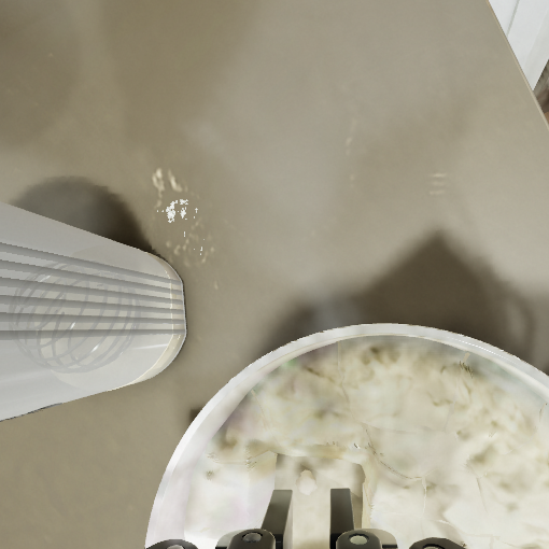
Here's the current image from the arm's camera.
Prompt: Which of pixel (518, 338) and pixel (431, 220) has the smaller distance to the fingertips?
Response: pixel (518, 338)

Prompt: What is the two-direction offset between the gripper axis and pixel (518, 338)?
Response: 0.092 m right / 0.063 m up

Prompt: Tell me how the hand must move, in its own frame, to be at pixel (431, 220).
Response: 0.056 m right / 0.120 m up / 0.039 m forward

